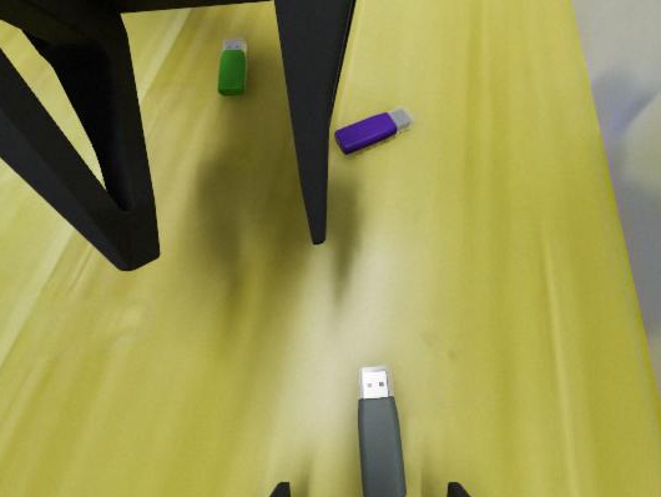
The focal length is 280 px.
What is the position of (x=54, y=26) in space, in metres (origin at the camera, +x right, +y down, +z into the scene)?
(-0.065, -0.053, 0.077)

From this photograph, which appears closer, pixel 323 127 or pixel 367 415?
pixel 323 127

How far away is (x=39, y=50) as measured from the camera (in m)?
0.088

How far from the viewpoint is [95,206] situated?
0.234 ft

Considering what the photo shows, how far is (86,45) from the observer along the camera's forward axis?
8.7 cm

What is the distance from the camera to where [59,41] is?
0.084 meters

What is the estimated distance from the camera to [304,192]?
0.068m

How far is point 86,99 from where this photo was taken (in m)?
0.088

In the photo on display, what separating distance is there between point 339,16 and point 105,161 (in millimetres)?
75

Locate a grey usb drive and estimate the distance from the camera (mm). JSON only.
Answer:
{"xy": [390, 472], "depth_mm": 113}

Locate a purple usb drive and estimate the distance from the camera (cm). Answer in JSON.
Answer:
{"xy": [377, 129], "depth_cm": 18.6}

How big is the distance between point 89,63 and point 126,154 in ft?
0.093

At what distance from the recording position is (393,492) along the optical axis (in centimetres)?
11.0

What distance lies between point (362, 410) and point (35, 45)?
163 mm

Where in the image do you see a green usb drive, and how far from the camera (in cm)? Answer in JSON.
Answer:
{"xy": [227, 75], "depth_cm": 21.4}

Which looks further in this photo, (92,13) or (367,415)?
(367,415)

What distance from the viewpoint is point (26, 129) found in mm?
60

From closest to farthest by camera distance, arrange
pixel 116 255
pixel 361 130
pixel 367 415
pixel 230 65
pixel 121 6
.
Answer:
pixel 116 255 → pixel 121 6 → pixel 367 415 → pixel 361 130 → pixel 230 65

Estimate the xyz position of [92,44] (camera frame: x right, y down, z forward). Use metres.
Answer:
(-0.064, -0.055, 0.086)
